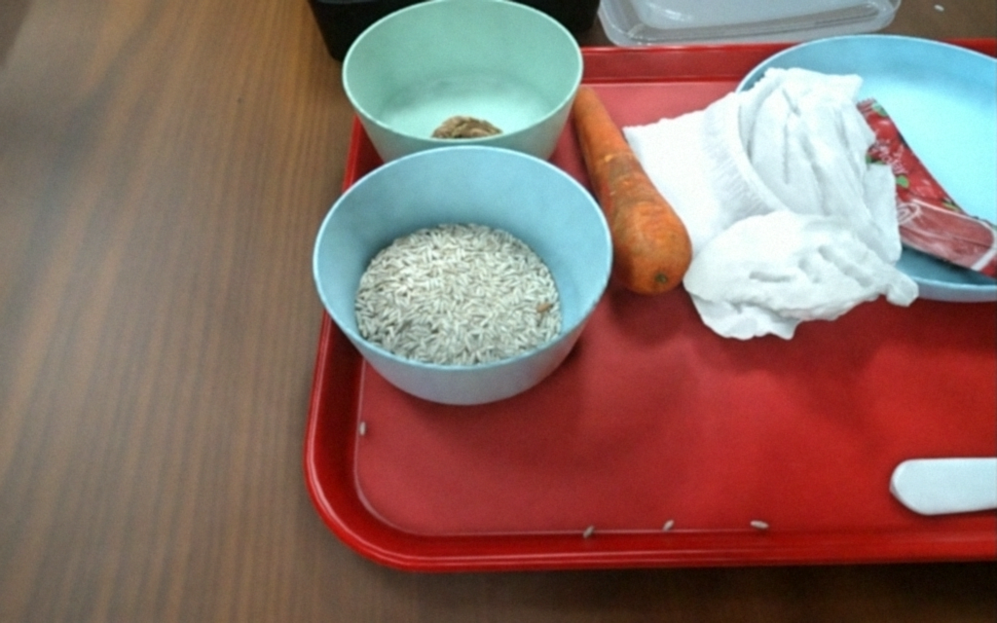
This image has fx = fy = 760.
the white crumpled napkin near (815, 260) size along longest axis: 8.0 cm.
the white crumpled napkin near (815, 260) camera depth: 31.9 cm.
